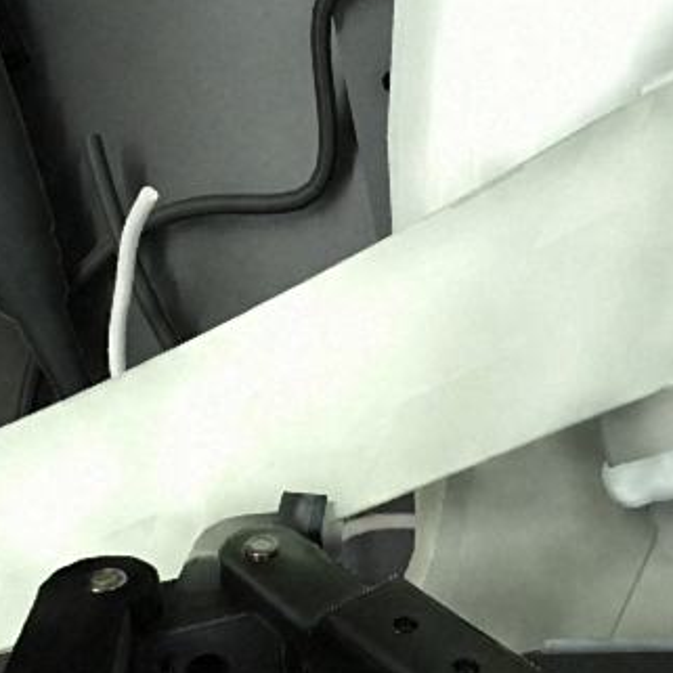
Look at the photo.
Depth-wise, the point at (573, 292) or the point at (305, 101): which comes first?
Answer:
point at (573, 292)
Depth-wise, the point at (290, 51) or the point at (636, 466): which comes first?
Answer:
point at (636, 466)
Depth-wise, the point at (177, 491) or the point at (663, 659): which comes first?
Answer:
point at (663, 659)
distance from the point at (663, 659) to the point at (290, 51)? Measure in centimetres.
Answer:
20.8
